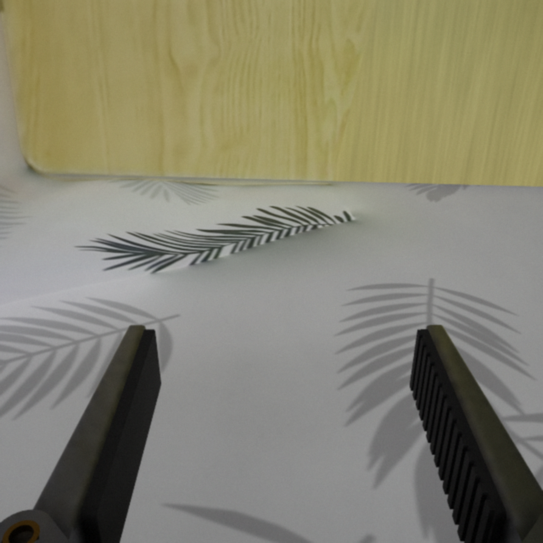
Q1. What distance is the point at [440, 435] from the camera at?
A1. 14.1 centimetres

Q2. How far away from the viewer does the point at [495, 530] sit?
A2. 11.0 centimetres

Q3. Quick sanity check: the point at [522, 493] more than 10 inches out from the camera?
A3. No

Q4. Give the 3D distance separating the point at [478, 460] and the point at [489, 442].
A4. 0.6 centimetres

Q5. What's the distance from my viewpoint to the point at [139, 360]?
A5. 15.0 centimetres

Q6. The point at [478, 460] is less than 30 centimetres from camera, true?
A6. Yes

